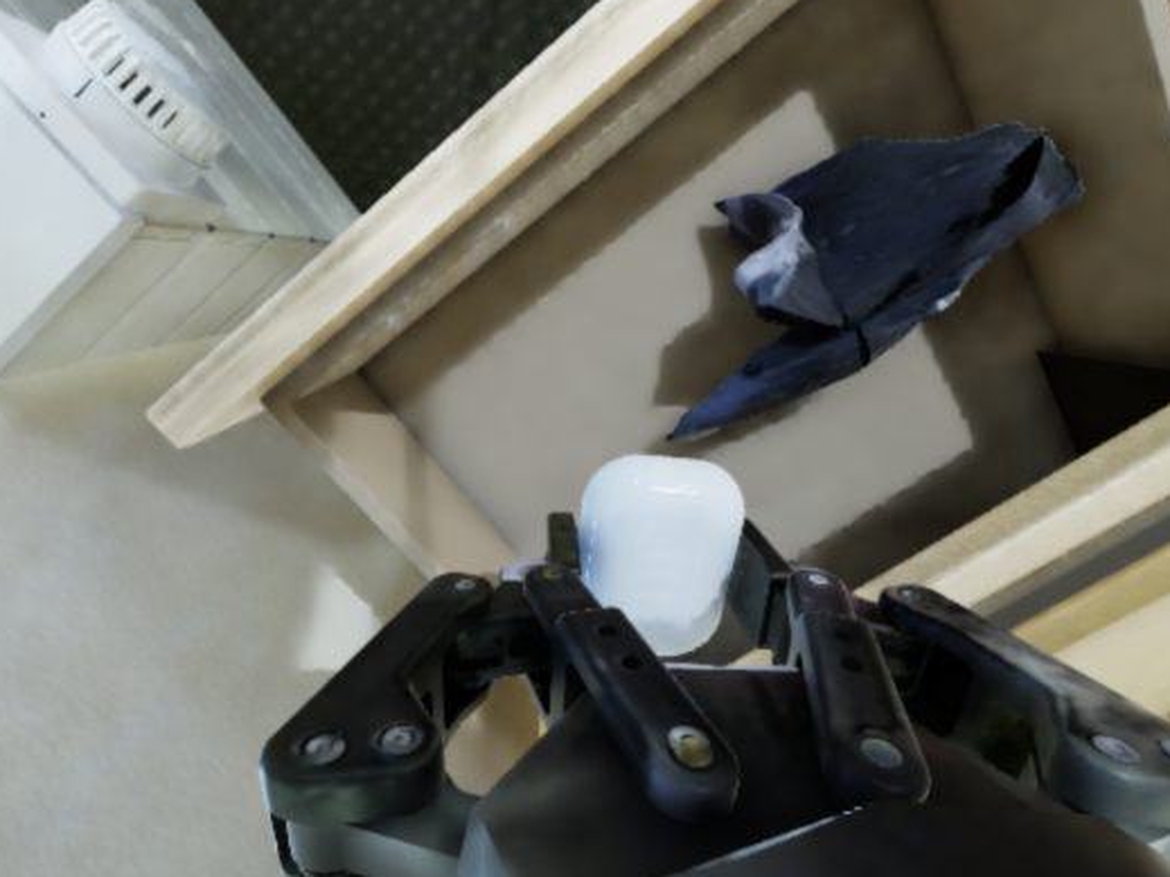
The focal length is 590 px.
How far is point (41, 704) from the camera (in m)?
0.23
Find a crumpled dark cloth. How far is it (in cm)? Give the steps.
Pixel: (855, 289)
Edge pixels: (812, 167), (890, 348)
Size in pixels = sqrt((890 - 812)^2 + (348 - 167)^2) = 197 px
Physical size: about 8.8 cm
Distance = focal length * physical size / size in pixels = 590 * 8.8 / 197 = 26.4 cm
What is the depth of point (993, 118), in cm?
27.2
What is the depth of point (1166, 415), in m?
0.21
